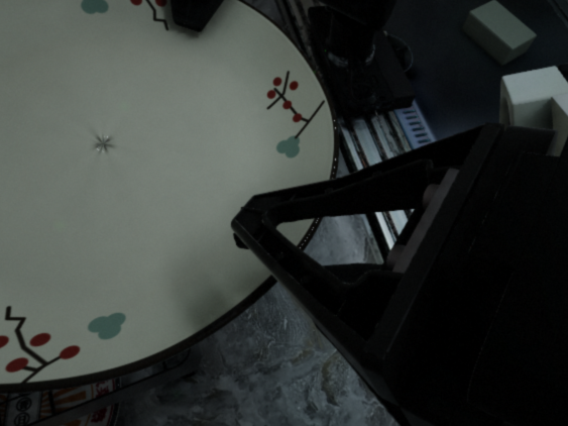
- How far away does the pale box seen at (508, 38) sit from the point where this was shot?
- Approximately 58.2 centimetres.
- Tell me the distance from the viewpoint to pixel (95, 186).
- Depth: 17.2 centimetres.
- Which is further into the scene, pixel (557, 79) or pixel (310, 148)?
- Looks like pixel (310, 148).
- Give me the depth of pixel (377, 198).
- Roughly 10.5 centimetres.
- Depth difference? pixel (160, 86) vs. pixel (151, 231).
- Around 3.4 centimetres, I think.
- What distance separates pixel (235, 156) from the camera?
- Maybe 18.1 centimetres.
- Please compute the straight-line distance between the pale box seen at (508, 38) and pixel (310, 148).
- Around 59.6 centimetres, point to point.
